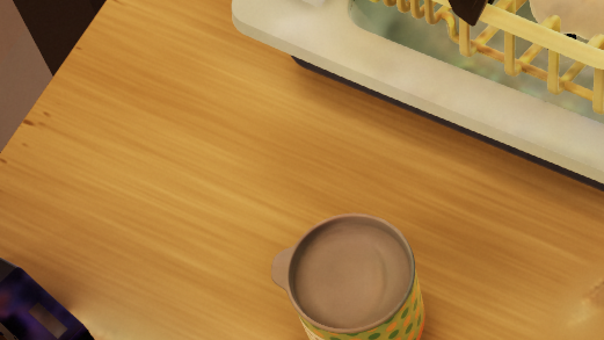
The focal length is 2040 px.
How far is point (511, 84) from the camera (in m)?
1.064
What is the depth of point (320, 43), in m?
1.025
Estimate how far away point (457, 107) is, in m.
0.998
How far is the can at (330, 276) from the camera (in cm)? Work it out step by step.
Real size ≈ 7.1 cm
Edges: (271, 276), (417, 276)
Size in the image = 417 − 271 = 146 px
Distance from the camera = focal length × real size ÷ size in the image = 2040 × 7.1 ÷ 146 = 99.2 cm
